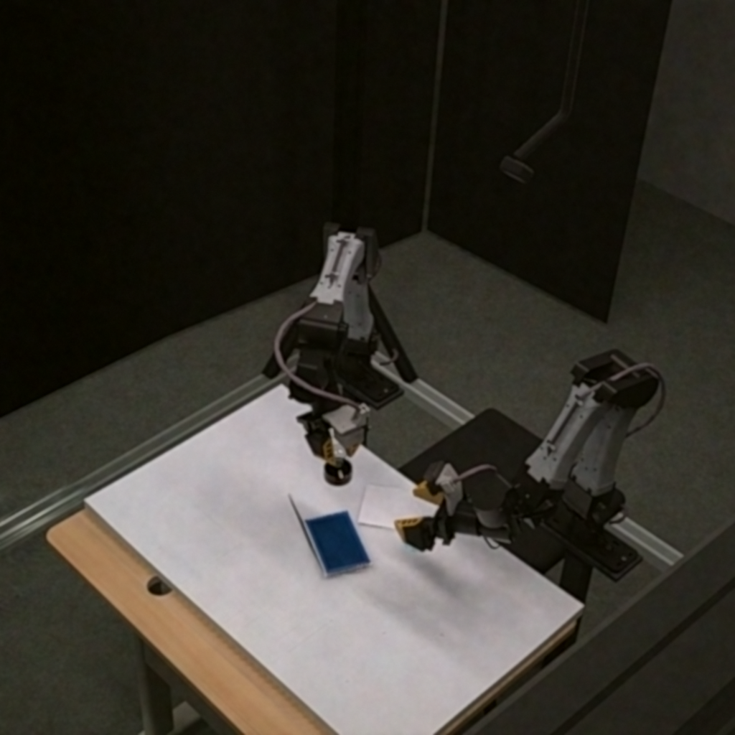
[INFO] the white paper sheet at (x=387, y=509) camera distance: 7.9 feet
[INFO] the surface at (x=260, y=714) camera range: 6.8 feet
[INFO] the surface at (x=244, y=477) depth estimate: 8.0 feet
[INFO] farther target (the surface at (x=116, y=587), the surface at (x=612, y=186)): the surface at (x=612, y=186)
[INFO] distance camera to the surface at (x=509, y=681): 7.0 feet
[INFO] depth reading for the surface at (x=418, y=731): 6.6 feet
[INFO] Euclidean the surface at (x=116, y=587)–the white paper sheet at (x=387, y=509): 1.7 feet
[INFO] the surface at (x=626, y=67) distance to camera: 11.6 feet
